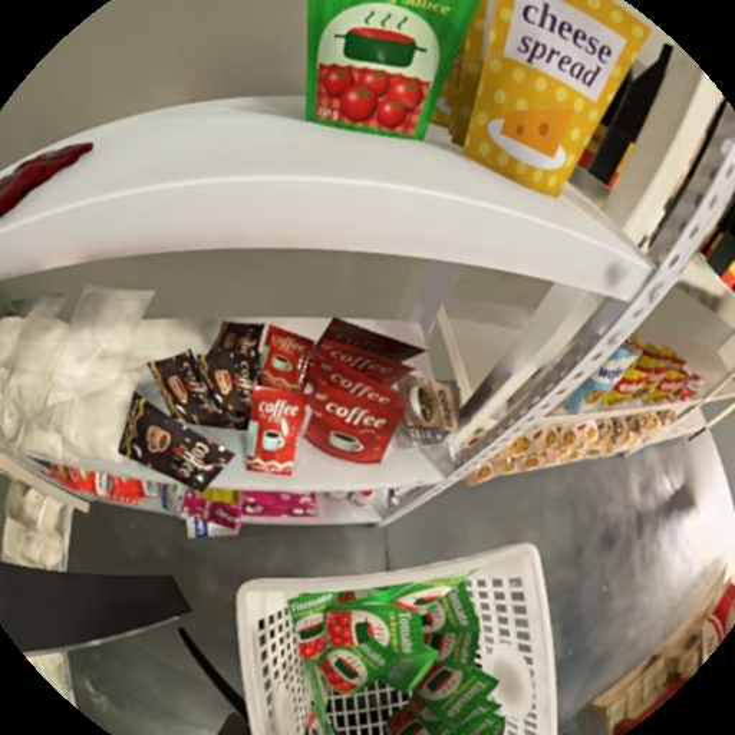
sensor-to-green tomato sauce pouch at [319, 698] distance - 10.2 in
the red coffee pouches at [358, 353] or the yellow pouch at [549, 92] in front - the yellow pouch
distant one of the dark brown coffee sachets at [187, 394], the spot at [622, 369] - the spot at [622, 369]
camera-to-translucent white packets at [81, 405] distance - 14.7 in
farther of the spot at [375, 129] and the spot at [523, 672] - the spot at [523, 672]
